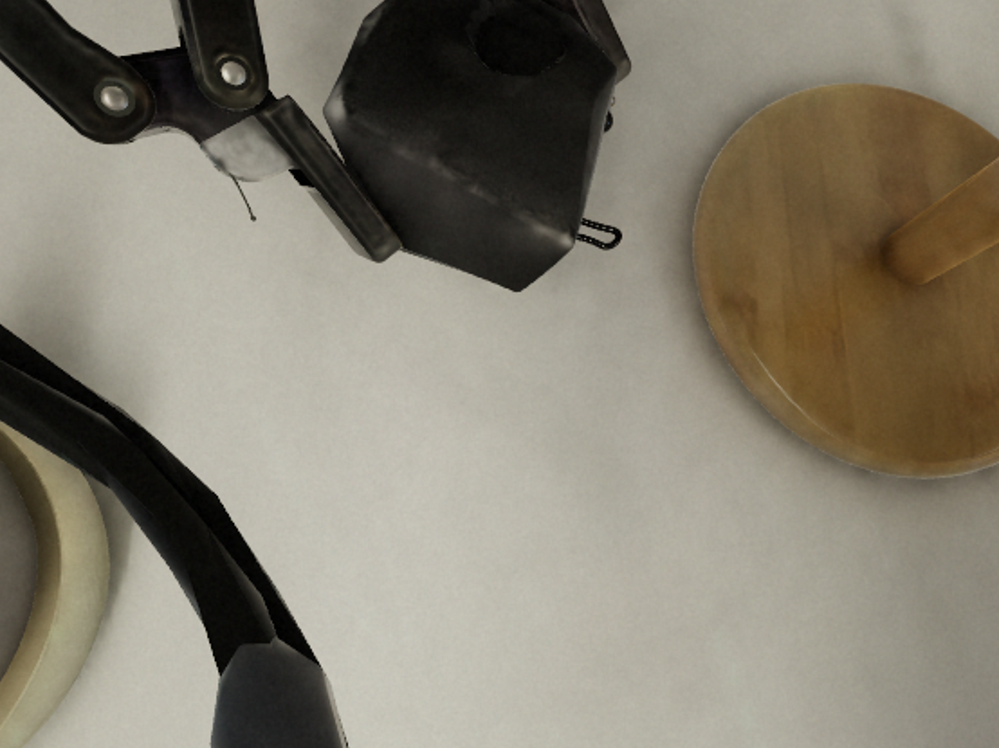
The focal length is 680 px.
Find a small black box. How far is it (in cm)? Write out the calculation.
Position in the image: (498, 98)
Endpoints: (427, 259), (553, 7)
Size in the image = √((553 − 427)² + (259 − 7)²) = 282 px
Physical size ≈ 6.4 cm
Distance = focal length × physical size ÷ size in the image = 680 × 6.4 ÷ 282 = 15.4 cm
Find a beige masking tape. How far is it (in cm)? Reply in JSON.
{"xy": [44, 489], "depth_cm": 18.4}
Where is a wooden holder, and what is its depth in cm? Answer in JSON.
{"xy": [861, 328], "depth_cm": 25.0}
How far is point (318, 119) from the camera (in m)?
0.26
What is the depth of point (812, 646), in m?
0.23
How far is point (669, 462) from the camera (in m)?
0.24
